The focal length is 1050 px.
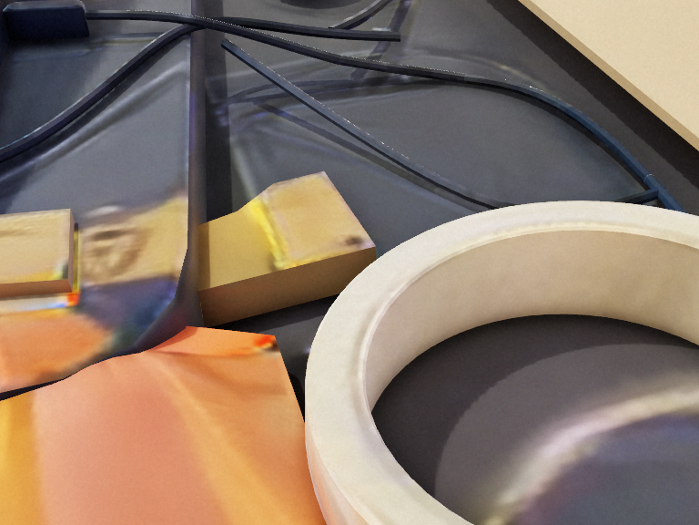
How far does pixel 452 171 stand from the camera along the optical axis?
26.6 centimetres

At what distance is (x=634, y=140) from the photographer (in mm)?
272

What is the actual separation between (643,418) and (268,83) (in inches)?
6.51

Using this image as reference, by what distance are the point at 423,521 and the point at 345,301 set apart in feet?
0.169

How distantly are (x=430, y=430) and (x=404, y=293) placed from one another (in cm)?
2.6

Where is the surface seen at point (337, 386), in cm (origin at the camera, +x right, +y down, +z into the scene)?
(-0.2, 2.0, 17.2)

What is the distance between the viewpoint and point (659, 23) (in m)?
0.284

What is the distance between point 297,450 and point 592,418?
0.184ft

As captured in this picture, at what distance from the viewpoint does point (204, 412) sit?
6.94 inches

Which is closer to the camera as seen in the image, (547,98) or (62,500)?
(62,500)

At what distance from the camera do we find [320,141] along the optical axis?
283 mm

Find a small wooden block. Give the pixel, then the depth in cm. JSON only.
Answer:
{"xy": [35, 260], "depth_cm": 20.7}

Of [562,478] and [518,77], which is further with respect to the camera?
[518,77]

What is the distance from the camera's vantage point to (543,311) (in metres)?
0.217

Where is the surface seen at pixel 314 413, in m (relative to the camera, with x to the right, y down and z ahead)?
(-0.006, 0.024, 0.167)

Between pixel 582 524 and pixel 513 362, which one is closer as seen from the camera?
pixel 582 524

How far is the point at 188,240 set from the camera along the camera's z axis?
0.216m

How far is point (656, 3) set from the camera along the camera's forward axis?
0.968 feet
